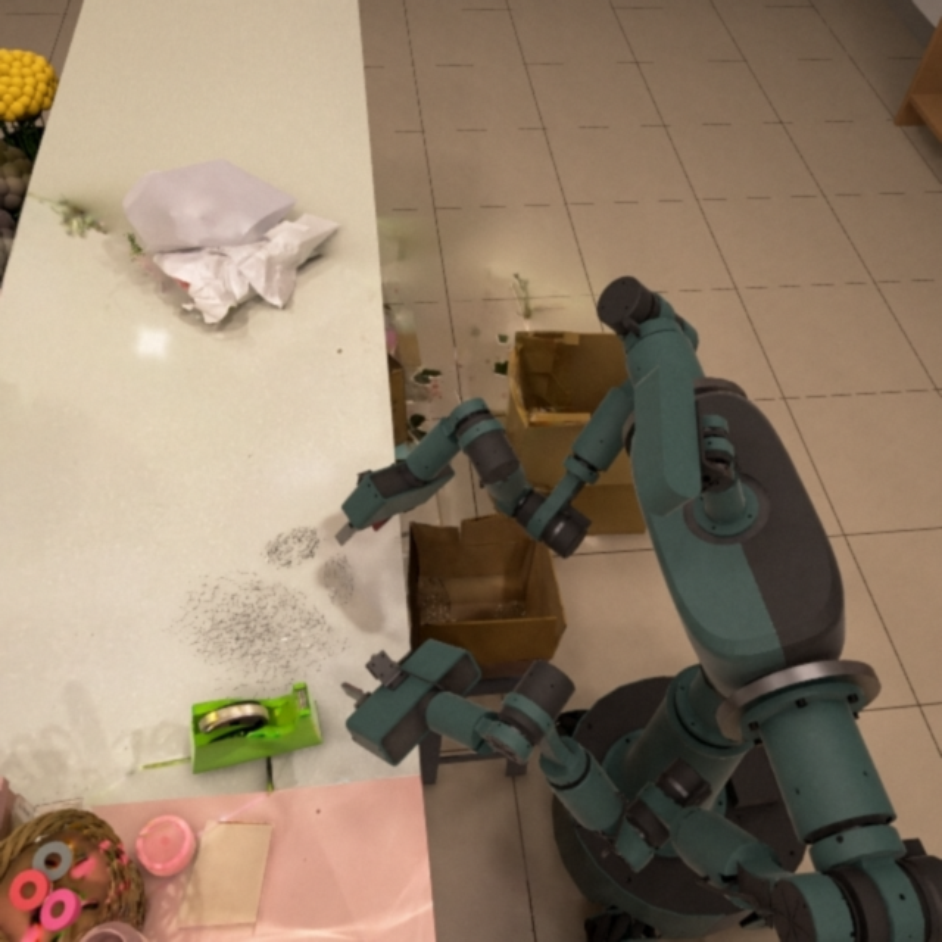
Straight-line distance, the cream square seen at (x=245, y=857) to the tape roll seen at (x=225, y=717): 171 mm.
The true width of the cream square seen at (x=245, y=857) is 84 mm.
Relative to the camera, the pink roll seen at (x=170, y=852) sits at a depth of 1074 mm.
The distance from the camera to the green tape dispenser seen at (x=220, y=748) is 1118 mm.
